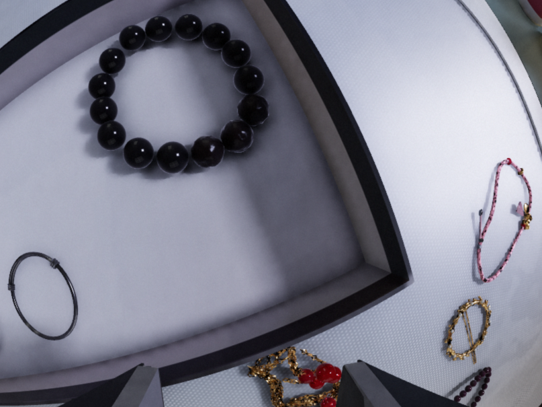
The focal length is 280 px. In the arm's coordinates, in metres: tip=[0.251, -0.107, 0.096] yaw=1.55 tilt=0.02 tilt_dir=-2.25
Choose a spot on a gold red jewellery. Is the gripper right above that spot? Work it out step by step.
Gold red jewellery: at (307, 375)
Going straight down, the gripper lands at: (247, 324)
Offset right in the image ≈ 0.031 m
Offset up in the image ≈ -0.027 m
Image right, in the arm's axes = (cos(yaw), sin(yaw)) = (cos(1.55), sin(1.55)) = (0.021, 1.000)
Image up, in the arm's axes = (-sin(yaw), cos(yaw)) = (-1.000, 0.021)
Move = offset right · image right + offset up · image up = 0.031 · (0.021, 1.000) + (-0.027) · (-1.000, 0.021) = (0.028, 0.030) m
New position = tip + move = (0.251, -0.107) + (0.028, 0.030) = (0.279, -0.077) m
Distance to move = √(0.028² + 0.030²) = 0.041 m
Lined up (within 0.02 m)? 0.041 ≥ 0.02, so no
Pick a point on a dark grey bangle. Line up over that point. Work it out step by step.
Dark grey bangle: at (55, 264)
Going straight down, the gripper lands at: (247, 324)
Offset right in the image ≈ -0.103 m
Offset up in the image ≈ 0.028 m
Image right, in the arm's axes = (cos(yaw), sin(yaw)) = (cos(1.55), sin(1.55)) = (0.021, 1.000)
Image up, in the arm's axes = (-sin(yaw), cos(yaw)) = (-1.000, 0.021)
Move = offset right · image right + offset up · image up = -0.103 · (0.021, 1.000) + 0.028 · (-1.000, 0.021) = (-0.030, -0.102) m
New position = tip + move = (0.251, -0.107) + (-0.030, -0.102) = (0.221, -0.209) m
Distance to move = √((-0.030)² + (-0.102)²) = 0.106 m
Already lined up (within 0.02 m)? 0.106 ≥ 0.02, so no
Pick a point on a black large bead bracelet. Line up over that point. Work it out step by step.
Black large bead bracelet: at (251, 115)
Going straight down, the gripper lands at: (247, 324)
Offset right in the image ≈ 0.001 m
Offset up in the image ≈ 0.099 m
Image right, in the arm's axes = (cos(yaw), sin(yaw)) = (cos(1.55), sin(1.55)) = (0.021, 1.000)
Image up, in the arm's axes = (-sin(yaw), cos(yaw)) = (-1.000, 0.021)
Move = offset right · image right + offset up · image up = 0.001 · (0.021, 1.000) + 0.099 · (-1.000, 0.021) = (-0.099, 0.003) m
New position = tip + move = (0.251, -0.107) + (-0.099, 0.003) = (0.152, -0.104) m
Distance to move = √((-0.099)² + 0.003²) = 0.099 m
Already lined up (within 0.02 m)? 0.099 ≥ 0.02, so no
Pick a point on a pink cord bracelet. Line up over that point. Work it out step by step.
Pink cord bracelet: at (527, 213)
Going straight down, the gripper lands at: (247, 324)
Offset right in the image ≈ 0.205 m
Offset up in the image ≈ 0.053 m
Image right, in the arm's axes = (cos(yaw), sin(yaw)) = (cos(1.55), sin(1.55)) = (0.021, 1.000)
Image up, in the arm's axes = (-sin(yaw), cos(yaw)) = (-1.000, 0.021)
Move = offset right · image right + offset up · image up = 0.205 · (0.021, 1.000) + 0.053 · (-1.000, 0.021) = (-0.049, 0.206) m
New position = tip + move = (0.251, -0.107) + (-0.049, 0.206) = (0.202, 0.099) m
Distance to move = √((-0.049)² + 0.206²) = 0.212 m
Already lined up (within 0.02 m)? 0.212 ≥ 0.02, so no
